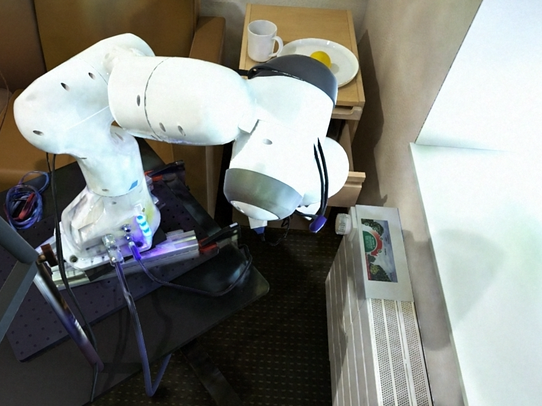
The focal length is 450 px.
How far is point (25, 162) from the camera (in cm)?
155.2
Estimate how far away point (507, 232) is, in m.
1.026
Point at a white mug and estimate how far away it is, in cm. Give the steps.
Pixel: (256, 33)
Endpoints: (248, 41), (282, 40)
Apparent span = √((282 - 248)² + (41 - 40)²) = 34 px
Real span ≈ 11.2 cm
Depth = focal length × real span / apparent span = 450 × 11.2 / 34 = 148.2 cm
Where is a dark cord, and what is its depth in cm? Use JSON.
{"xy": [165, 284], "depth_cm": 90.3}
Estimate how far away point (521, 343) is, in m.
0.865
